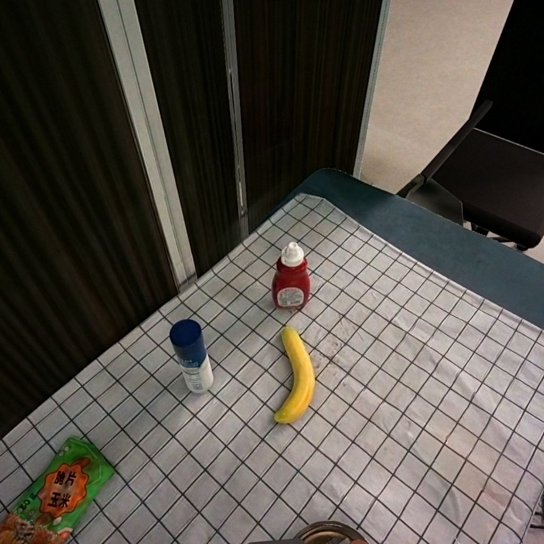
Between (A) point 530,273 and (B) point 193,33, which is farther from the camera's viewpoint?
(A) point 530,273

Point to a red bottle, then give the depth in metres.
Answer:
(291, 284), 0.823 metres

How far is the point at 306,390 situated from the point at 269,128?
835 mm

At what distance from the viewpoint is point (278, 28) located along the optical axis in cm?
111.0

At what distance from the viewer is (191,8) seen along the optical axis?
82.5cm

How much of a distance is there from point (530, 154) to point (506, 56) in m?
0.335

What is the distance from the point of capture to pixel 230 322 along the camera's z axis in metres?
0.875

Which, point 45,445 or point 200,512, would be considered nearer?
point 200,512

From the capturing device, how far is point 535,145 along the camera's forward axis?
1.561 m

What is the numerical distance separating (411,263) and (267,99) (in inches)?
24.30

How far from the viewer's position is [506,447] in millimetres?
725

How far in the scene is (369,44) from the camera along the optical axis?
1.288m

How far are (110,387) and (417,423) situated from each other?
21.05 inches

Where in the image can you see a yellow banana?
[300,363]

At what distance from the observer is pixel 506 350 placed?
833 mm

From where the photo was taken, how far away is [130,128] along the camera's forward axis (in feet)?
2.354

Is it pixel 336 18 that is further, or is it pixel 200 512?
pixel 336 18

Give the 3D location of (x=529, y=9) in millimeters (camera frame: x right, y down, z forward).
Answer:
(764, -778, 1325)

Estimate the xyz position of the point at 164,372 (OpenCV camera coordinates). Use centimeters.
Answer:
(-19.4, 18.2, 81.1)
